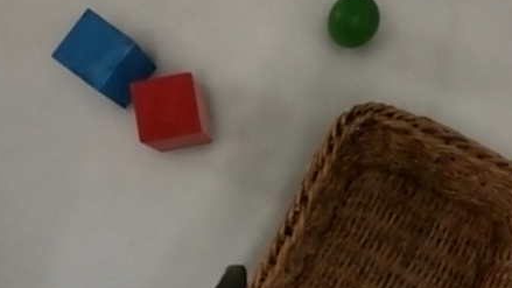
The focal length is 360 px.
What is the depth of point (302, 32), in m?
0.330
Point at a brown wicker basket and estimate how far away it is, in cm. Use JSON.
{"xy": [394, 134], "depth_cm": 26.4}
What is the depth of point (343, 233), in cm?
29.5
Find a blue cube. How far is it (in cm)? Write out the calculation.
Pixel: (117, 54)
Endpoints: (87, 83), (124, 33)
Size in pixels = sqrt((124 - 87)**2 + (83 - 33)**2) = 62 px
Physical size ~ 4.9 cm
Depth = focal length * physical size / size in pixels = 360 * 4.9 / 62 = 28.5 cm
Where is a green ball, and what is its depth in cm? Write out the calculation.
Pixel: (345, 21)
Endpoints: (335, 2), (371, 38)
Size in pixels = sqrt((371 - 335)**2 + (38 - 2)**2) = 51 px
Physical size ~ 4.2 cm
Depth = focal length * physical size / size in pixels = 360 * 4.2 / 51 = 29.6 cm
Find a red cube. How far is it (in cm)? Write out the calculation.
Pixel: (172, 114)
Endpoints: (164, 77), (177, 149)
Size in pixels = sqrt((177 - 164)**2 + (149 - 77)**2) = 73 px
Physical size ~ 6.1 cm
Depth = focal length * physical size / size in pixels = 360 * 6.1 / 73 = 30.1 cm
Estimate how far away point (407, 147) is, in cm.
27.9
